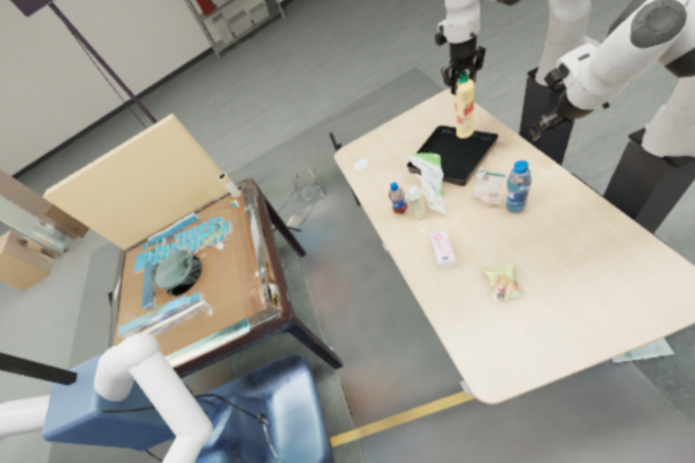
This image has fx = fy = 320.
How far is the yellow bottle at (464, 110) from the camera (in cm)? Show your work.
Real span ≈ 19.6 cm
Edge pixels: (464, 83), (464, 138)
Span in pixels = 138 − 83 = 55 px
Depth = focal length × real span ÷ span in pixels = 320 × 19.6 ÷ 55 = 114.0 cm
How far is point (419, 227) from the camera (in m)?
1.298
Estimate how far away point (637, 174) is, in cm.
103.0
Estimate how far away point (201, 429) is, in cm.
78.8
